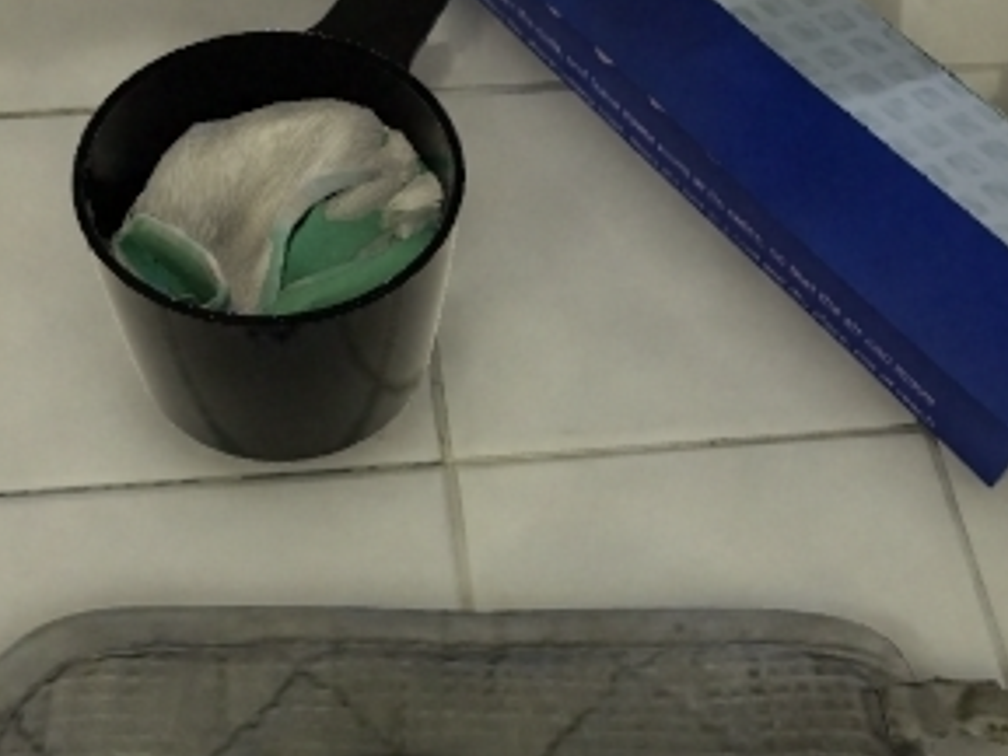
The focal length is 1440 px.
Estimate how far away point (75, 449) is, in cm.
32.0
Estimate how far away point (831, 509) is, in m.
0.321
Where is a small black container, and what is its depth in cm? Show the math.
Pixel: (372, 351)
Opposite edges: (81, 135), (465, 188)
Apparent span = sqrt((465 - 81)^2 + (188 - 135)^2) = 388 px
Real span: about 7.8 cm
Distance = focal length * real span / apparent span = 1440 * 7.8 / 388 = 28.9 cm
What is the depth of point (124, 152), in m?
0.303
